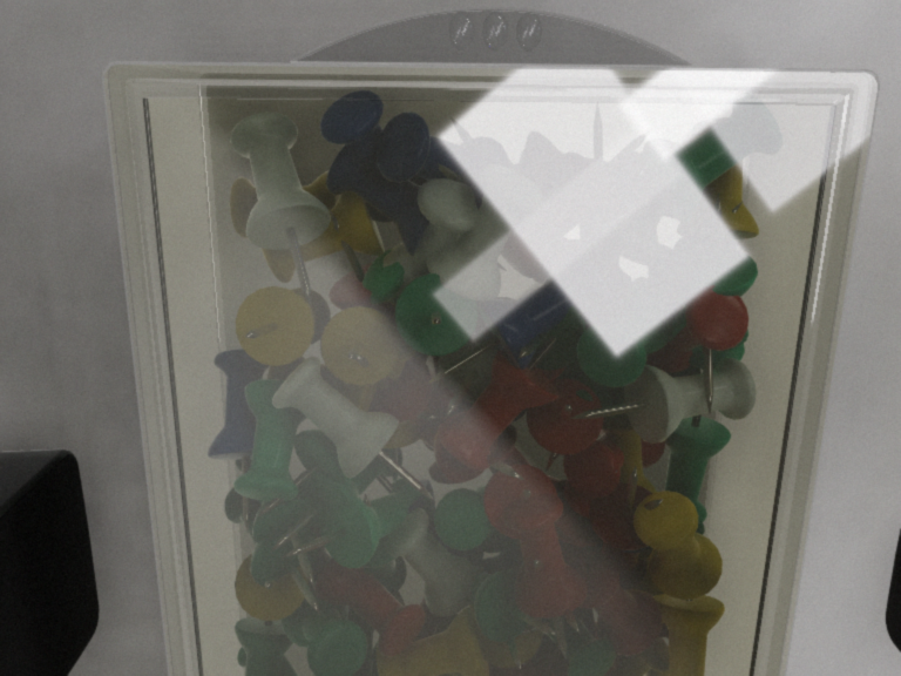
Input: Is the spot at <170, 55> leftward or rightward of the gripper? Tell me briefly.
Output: Looks like left.
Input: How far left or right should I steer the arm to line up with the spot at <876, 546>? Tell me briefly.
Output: 56 millimeters to the right, approximately.
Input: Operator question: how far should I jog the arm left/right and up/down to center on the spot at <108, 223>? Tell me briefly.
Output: 47 millimeters to the left and 29 millimeters up to line up with the spot at <108, 223>.
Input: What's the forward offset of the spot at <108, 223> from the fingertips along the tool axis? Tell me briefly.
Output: That'd be 12 millimeters.
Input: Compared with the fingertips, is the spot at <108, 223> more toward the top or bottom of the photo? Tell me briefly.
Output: The spot at <108, 223> is nearer the top of the photo than the fingertips.
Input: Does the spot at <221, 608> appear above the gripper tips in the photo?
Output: No.
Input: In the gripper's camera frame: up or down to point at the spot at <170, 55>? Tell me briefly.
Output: Up in the wrist-cam view.
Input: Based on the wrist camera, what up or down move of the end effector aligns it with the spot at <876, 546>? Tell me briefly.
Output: 17 millimeters down relative to the gripper axis.
